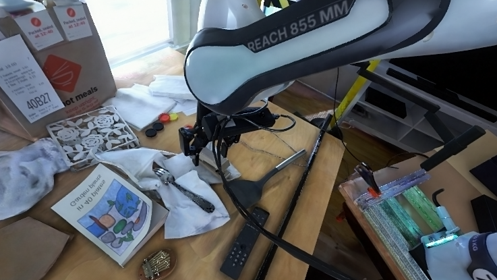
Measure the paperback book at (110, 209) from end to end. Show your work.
True size ≈ 20.2 cm
Edges: (79, 184), (147, 240)
Size in the image = √((147 − 79)² + (240 − 184)²) = 88 px
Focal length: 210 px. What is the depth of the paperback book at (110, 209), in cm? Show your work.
Depth = focal length × true size ÷ size in the image = 210 × 20.2 ÷ 88 = 48.2 cm
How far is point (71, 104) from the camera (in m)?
0.581
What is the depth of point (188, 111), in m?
0.750
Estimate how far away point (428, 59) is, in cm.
164.0
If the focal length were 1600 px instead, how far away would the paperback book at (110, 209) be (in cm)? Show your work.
Depth = focal length × true size ÷ size in the image = 1600 × 20.2 ÷ 88 = 367.3 cm
